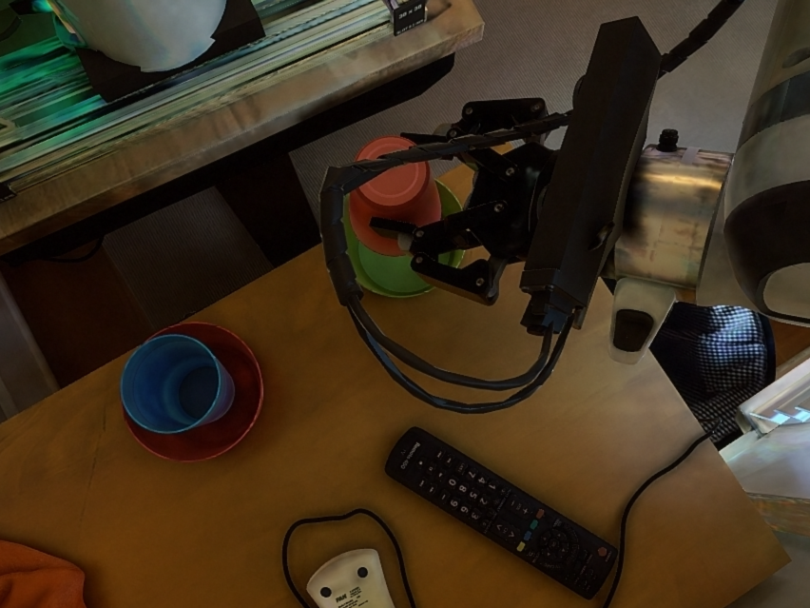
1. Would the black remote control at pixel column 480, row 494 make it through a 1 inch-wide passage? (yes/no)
No.
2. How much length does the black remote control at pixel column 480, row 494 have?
Roughly 8.5 inches.
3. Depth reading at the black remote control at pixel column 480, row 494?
Depth: 20.5 inches.
